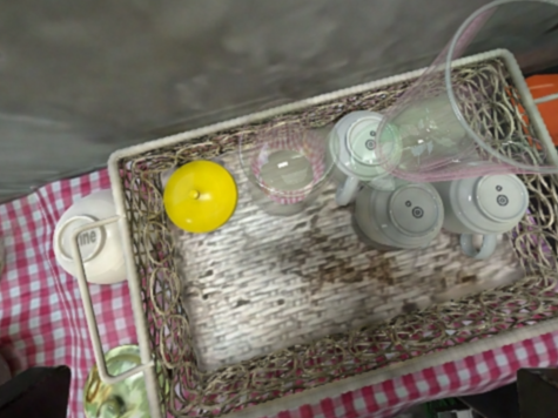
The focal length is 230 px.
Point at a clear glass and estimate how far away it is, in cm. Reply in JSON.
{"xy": [546, 62], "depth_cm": 11.0}
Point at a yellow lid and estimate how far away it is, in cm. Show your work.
Position in the image: (203, 182)
Edge pixels: (163, 196), (238, 196)
Apparent size = 238 - 163 = 75 px
Actual size ≈ 8.7 cm
Depth = focal length · actual size / apparent size = 230 · 8.7 / 75 = 26.7 cm
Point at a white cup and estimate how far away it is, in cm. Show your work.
Position in the image: (398, 214)
Edge pixels: (399, 191), (399, 247)
Apparent size = 247 - 191 = 56 px
Actual size ≈ 5.7 cm
Depth = focal length · actual size / apparent size = 230 · 5.7 / 56 = 23.4 cm
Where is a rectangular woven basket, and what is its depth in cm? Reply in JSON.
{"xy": [313, 267], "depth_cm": 26.9}
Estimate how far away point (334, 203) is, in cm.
27.9
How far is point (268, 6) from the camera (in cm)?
14.0
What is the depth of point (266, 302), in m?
0.264
